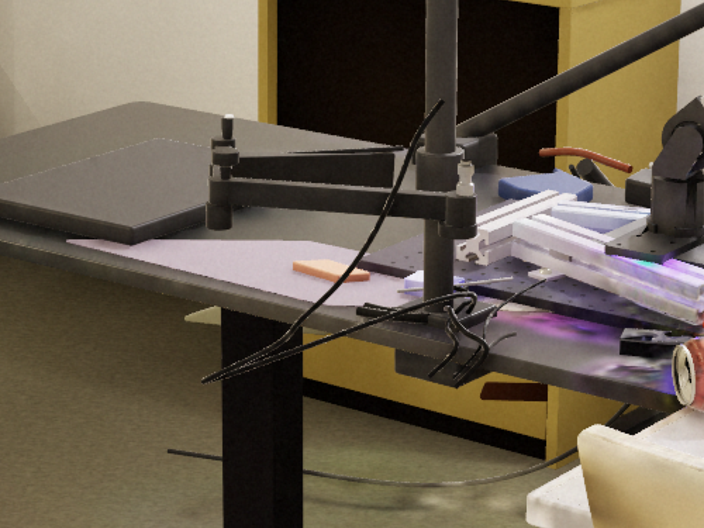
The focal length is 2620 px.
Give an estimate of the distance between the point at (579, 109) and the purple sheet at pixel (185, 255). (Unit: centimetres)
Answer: 139
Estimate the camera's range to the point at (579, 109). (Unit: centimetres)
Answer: 411
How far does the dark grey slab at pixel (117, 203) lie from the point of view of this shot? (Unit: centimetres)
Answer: 297
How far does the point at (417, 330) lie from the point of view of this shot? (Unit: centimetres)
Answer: 262
